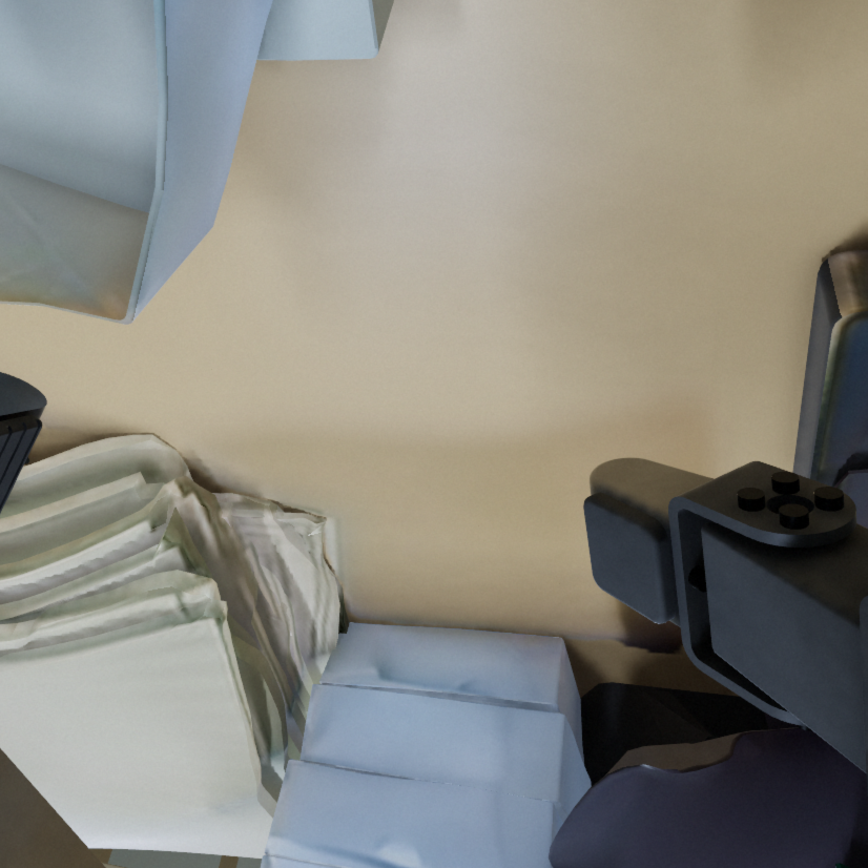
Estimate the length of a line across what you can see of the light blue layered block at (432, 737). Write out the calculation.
True size ~ 14.9 cm
Edge pixels: (307, 708), (587, 773)
Size in the image = sqrt((587 - 307)**2 + (773 - 708)**2) = 287 px
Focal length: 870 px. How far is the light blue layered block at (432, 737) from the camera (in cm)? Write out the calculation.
Distance from the camera = focal length * true size / size in the image = 870 * 14.9 / 287 = 45.2 cm
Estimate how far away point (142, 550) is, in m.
0.391
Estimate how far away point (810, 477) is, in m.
0.274
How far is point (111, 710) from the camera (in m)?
0.414
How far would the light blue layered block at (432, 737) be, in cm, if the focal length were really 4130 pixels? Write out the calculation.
Distance from the camera = focal length * true size / size in the image = 4130 * 14.9 / 287 = 214.4 cm
